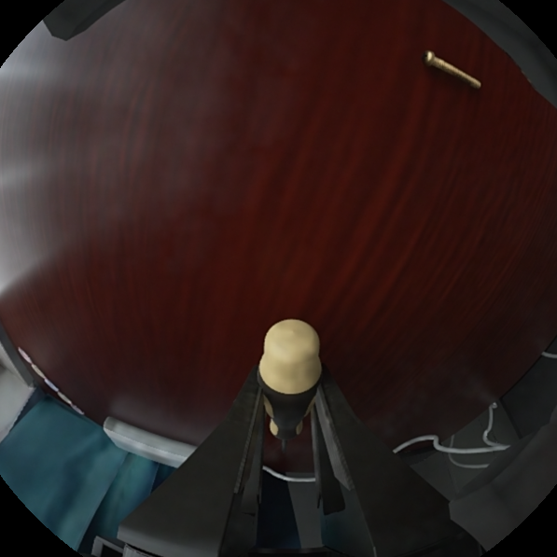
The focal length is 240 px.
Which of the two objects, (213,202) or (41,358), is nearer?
(213,202)

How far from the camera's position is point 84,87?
0.050 metres

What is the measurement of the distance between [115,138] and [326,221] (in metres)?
0.087

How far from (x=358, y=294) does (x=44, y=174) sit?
160 millimetres

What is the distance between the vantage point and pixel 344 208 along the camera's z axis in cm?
8.0

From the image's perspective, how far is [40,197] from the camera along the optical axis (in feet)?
0.237

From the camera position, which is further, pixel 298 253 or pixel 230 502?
pixel 298 253

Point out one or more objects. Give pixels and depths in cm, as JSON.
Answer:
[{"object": "cable", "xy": [463, 451], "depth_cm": 12.0}, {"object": "white power bank", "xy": [158, 451], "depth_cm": 18.4}, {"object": "brass screw", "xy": [426, 60], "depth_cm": 4.5}]

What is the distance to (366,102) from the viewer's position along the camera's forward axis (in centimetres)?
6.0

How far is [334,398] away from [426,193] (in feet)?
0.267

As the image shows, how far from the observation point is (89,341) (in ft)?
0.401

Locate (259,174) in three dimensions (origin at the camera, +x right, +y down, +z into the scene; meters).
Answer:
(-0.006, -0.035, 0.074)

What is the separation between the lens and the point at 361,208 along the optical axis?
0.080 meters

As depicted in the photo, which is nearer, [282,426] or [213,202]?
[213,202]

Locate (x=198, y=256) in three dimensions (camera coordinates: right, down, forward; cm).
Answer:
(-3.2, -0.9, 9.0)

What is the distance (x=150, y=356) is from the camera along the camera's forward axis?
0.409 ft

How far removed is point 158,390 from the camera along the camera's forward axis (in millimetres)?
146

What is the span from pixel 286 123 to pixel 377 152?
0.105 ft
